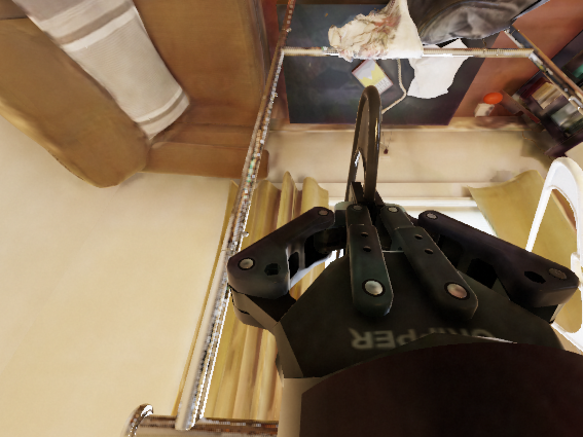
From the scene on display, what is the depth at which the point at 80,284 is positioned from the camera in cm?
144.2

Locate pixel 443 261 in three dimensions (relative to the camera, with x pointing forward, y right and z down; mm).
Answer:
(78, 55, 14)

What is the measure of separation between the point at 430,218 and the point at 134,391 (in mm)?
1452

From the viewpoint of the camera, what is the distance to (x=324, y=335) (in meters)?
0.067

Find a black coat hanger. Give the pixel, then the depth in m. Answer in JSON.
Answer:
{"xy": [369, 136], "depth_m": 0.118}

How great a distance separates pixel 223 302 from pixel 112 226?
5.355 feet

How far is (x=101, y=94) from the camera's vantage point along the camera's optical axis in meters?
1.056

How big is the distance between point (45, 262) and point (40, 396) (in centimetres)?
59.2

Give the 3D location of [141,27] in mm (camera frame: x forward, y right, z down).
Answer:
(949, -584, -781)

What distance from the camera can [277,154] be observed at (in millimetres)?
1744

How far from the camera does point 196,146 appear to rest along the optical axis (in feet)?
4.400

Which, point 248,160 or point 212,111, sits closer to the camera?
point 248,160

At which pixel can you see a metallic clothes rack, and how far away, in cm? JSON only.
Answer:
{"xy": [196, 391], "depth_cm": 26.8}

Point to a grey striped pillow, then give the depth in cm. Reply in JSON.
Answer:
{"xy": [80, 4], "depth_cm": 78.2}

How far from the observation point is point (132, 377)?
1.186 m

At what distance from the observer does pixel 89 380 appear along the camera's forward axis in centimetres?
120.7

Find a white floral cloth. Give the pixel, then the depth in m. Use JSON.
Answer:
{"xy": [400, 37], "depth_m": 0.561}

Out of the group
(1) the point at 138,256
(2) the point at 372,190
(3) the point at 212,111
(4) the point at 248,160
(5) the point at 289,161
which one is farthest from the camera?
(5) the point at 289,161

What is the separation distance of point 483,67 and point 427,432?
2.005 metres

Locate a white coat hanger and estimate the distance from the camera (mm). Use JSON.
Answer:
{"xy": [575, 193], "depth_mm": 172}

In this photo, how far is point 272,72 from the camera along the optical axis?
1.798 feet

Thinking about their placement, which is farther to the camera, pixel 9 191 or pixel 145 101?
pixel 9 191
